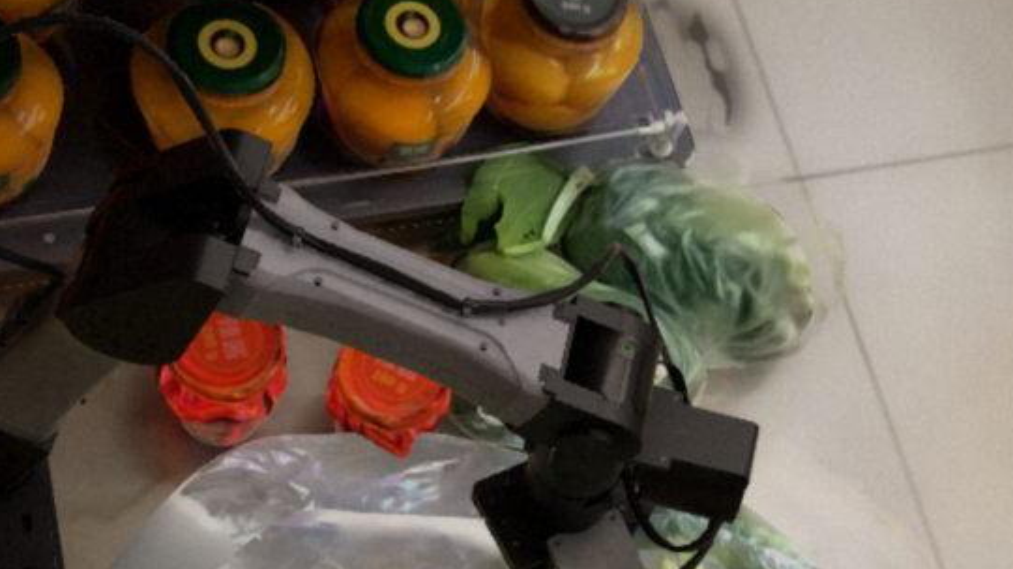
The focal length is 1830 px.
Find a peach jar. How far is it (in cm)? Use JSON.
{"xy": [394, 70], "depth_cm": 136.1}
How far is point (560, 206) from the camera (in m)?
1.51
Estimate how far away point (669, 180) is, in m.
1.53
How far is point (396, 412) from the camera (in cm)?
136.8
